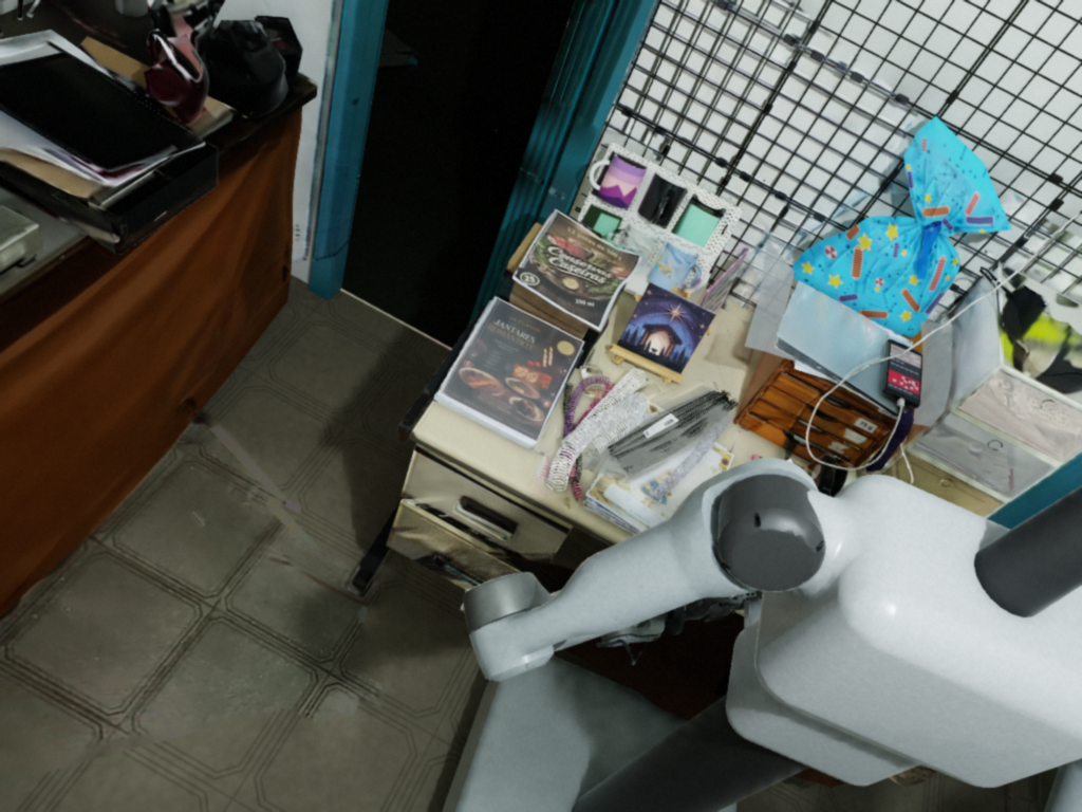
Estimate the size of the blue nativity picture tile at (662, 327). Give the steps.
Real size ≈ 15.1 cm
Edges: (634, 313), (698, 345)
Size in pixels = √((698 − 634)² + (345 − 313)²) = 72 px
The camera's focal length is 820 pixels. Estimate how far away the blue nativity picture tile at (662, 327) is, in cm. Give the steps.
Distance = focal length × real size / size in pixels = 820 × 15.1 / 72 = 172.0 cm
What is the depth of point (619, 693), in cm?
179.8
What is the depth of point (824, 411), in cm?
164.3
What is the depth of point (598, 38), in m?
1.74
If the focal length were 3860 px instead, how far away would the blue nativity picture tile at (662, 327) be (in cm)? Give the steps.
Distance = focal length × real size / size in pixels = 3860 × 15.1 / 72 = 809.5 cm
